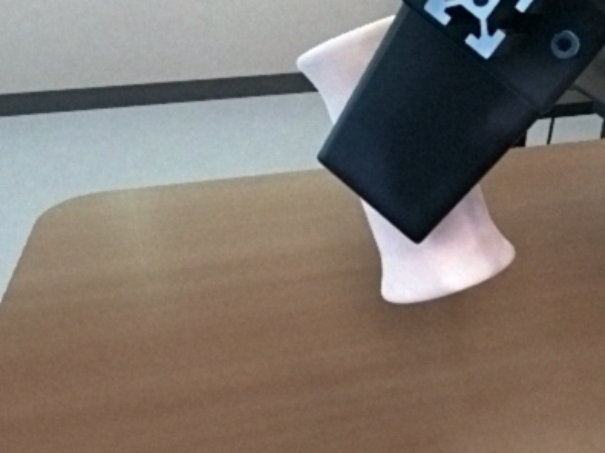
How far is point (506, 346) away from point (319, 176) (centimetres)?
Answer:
From point (506, 346) to point (319, 176) it is 11.9 centimeters.
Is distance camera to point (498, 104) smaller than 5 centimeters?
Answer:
Nope
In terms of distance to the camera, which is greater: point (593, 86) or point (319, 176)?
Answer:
Of point (593, 86) and point (319, 176), the one with the larger depth is point (593, 86).
